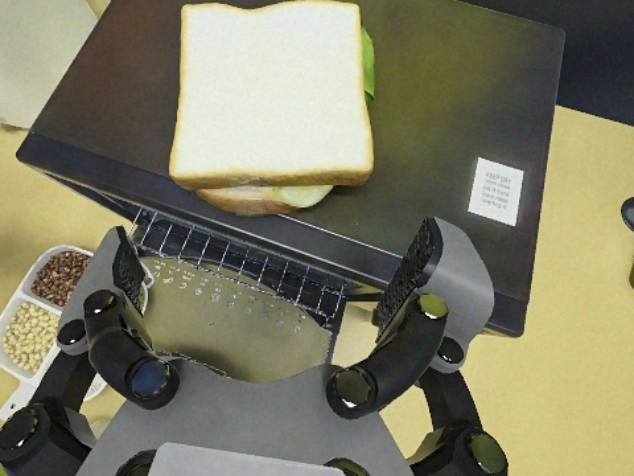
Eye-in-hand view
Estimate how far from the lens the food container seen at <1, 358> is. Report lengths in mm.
263
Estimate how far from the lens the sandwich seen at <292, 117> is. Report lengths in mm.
149
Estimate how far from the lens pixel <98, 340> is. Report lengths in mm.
57
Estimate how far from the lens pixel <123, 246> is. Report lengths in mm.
94
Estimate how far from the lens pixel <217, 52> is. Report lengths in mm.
152
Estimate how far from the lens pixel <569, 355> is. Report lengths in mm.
388
